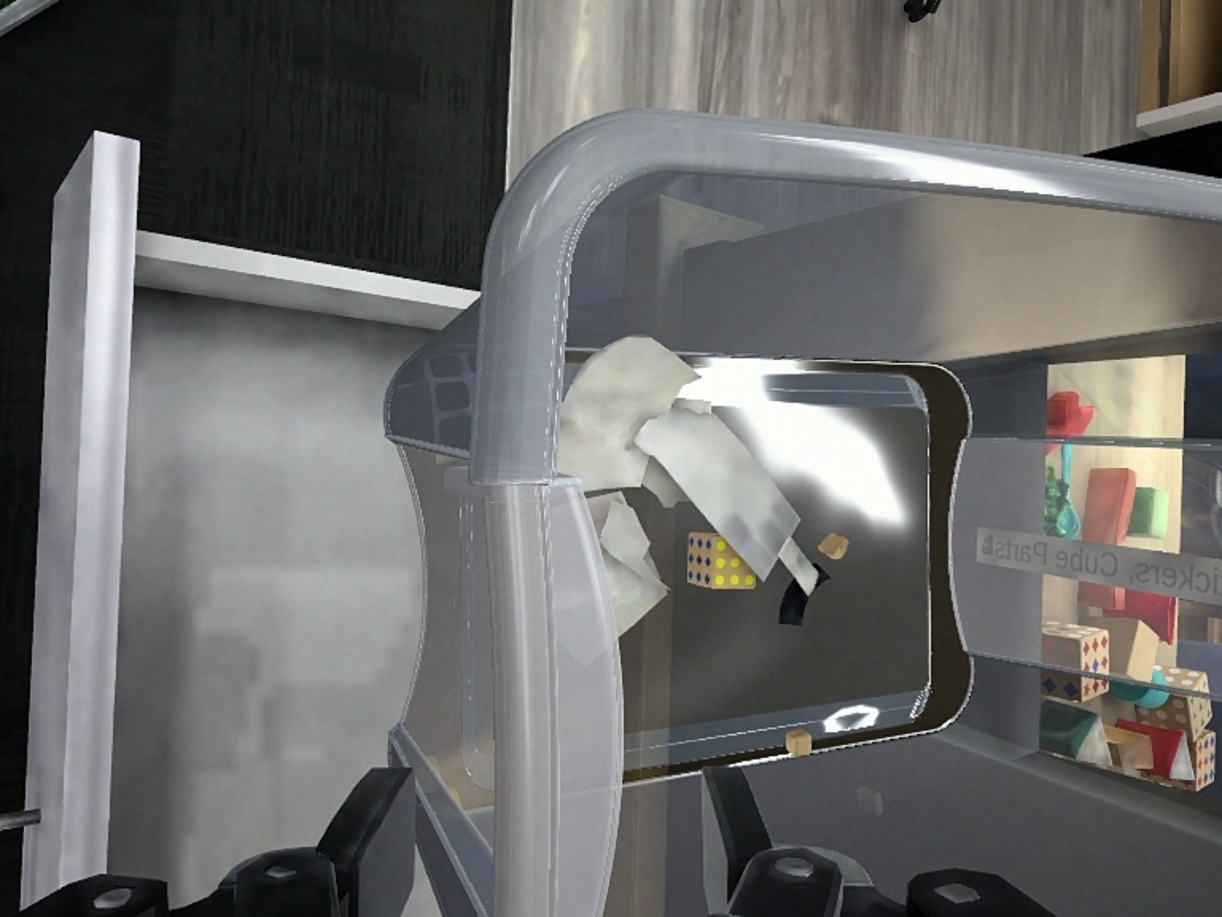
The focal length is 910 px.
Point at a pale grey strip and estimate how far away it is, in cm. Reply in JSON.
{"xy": [715, 454], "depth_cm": 51.4}
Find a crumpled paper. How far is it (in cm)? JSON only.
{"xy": [632, 548], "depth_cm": 50.0}
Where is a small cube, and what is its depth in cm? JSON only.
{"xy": [705, 567], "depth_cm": 50.1}
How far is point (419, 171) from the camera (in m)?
1.387
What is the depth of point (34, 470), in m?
1.080
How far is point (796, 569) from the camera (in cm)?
50.8
